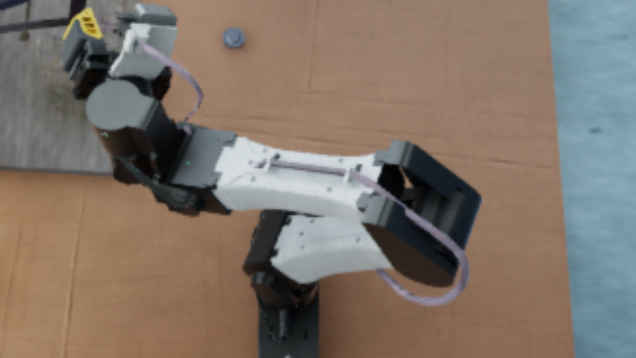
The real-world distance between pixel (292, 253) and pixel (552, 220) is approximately 41 centimetres.
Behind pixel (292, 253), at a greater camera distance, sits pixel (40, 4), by 30 centimetres.
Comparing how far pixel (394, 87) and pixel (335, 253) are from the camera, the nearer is pixel (335, 253).
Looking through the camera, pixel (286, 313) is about 172 centimetres away.
